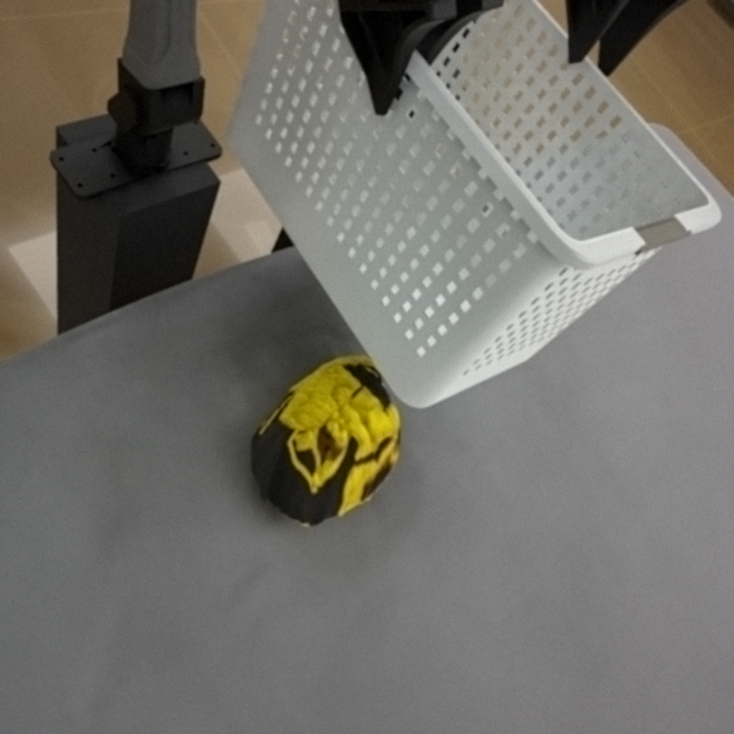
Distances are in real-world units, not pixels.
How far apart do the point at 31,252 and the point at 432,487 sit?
0.977 meters

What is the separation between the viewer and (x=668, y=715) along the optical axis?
0.762 meters

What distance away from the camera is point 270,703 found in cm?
61.5

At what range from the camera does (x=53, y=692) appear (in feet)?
1.833

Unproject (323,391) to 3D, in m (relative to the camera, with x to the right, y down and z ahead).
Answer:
(-0.044, 0.024, 0.683)

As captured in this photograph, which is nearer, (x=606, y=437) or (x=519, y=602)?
(x=519, y=602)

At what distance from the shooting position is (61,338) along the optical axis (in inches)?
27.56

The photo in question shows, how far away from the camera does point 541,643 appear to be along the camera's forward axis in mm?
742

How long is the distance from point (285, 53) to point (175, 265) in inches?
18.04

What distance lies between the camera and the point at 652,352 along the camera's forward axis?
3.345 ft

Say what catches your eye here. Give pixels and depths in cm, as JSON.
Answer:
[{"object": "white laundry basket", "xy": [322, 154], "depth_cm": 58.2}]

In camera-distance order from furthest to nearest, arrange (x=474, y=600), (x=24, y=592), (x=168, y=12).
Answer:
1. (x=474, y=600)
2. (x=168, y=12)
3. (x=24, y=592)

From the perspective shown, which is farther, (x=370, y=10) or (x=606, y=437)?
(x=606, y=437)

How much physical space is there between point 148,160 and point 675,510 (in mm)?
798

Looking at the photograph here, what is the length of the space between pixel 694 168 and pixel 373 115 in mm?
1005

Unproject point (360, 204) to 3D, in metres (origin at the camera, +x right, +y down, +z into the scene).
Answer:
(-0.005, -0.135, 0.565)

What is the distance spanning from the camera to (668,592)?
0.837 meters

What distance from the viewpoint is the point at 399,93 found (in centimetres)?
50.8
